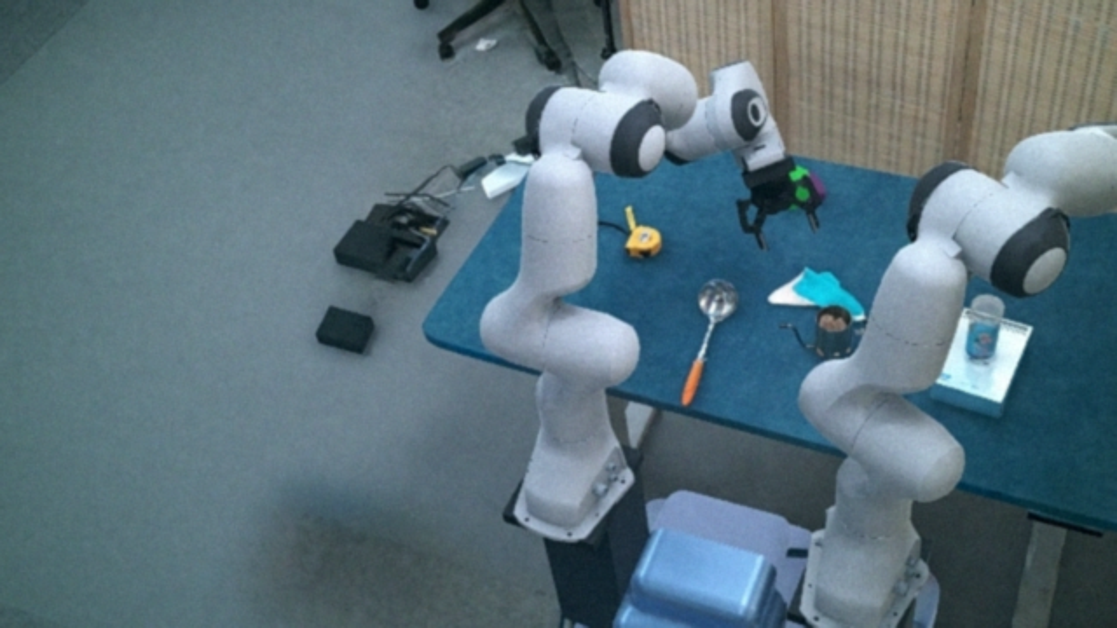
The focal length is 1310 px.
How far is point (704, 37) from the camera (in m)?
3.41
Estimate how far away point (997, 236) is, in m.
1.59
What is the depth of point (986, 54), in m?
2.92
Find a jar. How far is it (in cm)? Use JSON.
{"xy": [985, 341], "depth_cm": 221.9}
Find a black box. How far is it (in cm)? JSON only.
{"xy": [344, 335], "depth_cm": 358.8}
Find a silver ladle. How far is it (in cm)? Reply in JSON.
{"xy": [723, 302], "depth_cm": 247.3}
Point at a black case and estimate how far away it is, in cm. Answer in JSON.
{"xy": [376, 243], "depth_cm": 380.0}
